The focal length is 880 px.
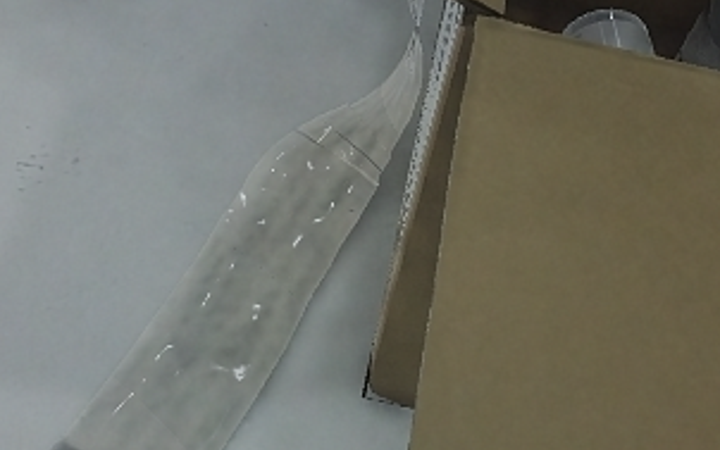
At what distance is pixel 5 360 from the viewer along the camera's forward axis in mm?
289

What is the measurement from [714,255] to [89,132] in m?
0.27

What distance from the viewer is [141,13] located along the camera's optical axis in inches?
15.40

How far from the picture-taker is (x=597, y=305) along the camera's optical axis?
0.12 meters

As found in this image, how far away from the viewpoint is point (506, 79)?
0.499 feet

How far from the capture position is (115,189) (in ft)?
1.09

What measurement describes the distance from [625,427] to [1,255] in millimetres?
256

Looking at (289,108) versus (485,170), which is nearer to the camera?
(485,170)

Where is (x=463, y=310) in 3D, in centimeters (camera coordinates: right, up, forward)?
(1.4, -1.2, 12.1)

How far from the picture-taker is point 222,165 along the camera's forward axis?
1.135 feet

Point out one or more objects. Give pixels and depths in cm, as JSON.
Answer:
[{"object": "clear tape strip", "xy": [137, 429], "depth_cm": 27.6}]

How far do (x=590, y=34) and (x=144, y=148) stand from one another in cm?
18.5

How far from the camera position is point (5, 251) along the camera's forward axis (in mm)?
313

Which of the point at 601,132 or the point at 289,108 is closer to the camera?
the point at 601,132

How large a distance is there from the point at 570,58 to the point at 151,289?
0.20 m

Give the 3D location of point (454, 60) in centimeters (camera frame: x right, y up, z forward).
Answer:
(1.9, 3.3, 17.2)

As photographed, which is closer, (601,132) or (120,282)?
(601,132)

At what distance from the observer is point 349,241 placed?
0.33 m
